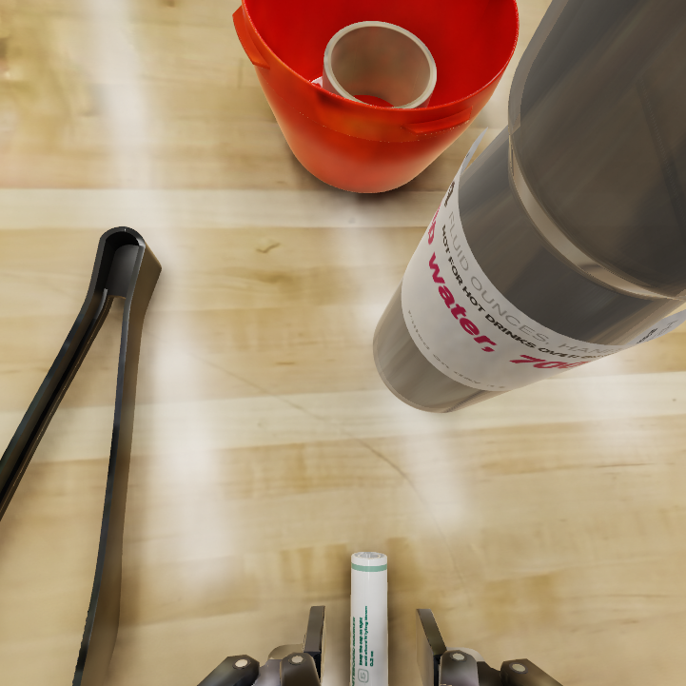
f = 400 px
Aligning the TCP with the point at (518, 622) requires a shift to the right.
